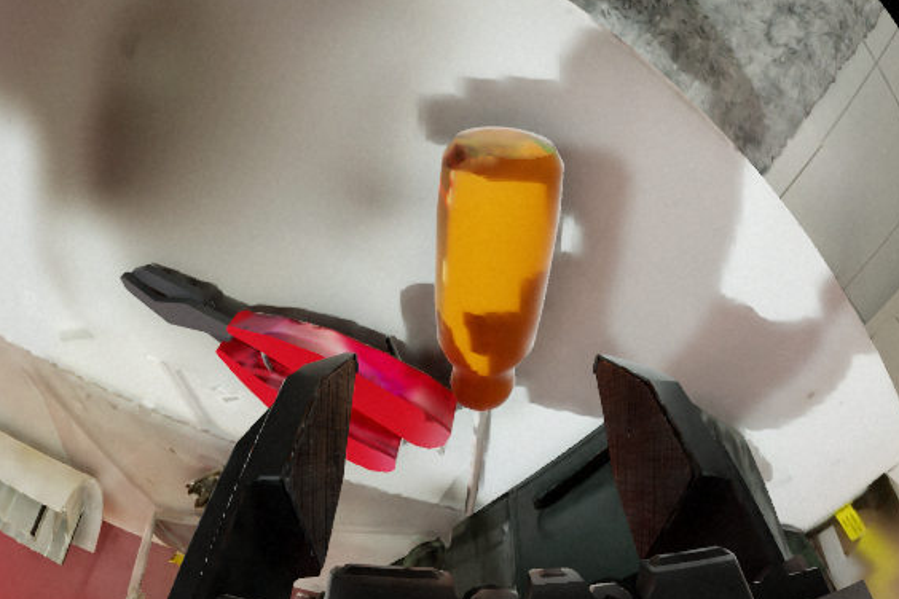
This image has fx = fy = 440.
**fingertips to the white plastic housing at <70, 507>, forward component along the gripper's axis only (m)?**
0.040 m in the pointing direction.

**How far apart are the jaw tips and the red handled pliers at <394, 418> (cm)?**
The fingertips are 5.0 cm from the red handled pliers at <394, 418>.

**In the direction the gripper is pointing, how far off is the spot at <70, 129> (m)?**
Estimated 0.019 m.

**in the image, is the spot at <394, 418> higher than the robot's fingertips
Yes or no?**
No.

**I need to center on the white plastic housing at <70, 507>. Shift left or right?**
Going by the photo, left.

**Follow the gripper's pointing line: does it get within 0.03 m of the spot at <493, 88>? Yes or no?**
No.

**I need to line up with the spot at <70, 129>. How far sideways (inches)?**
Roughly 5.0 in left for the spot at <70, 129>.

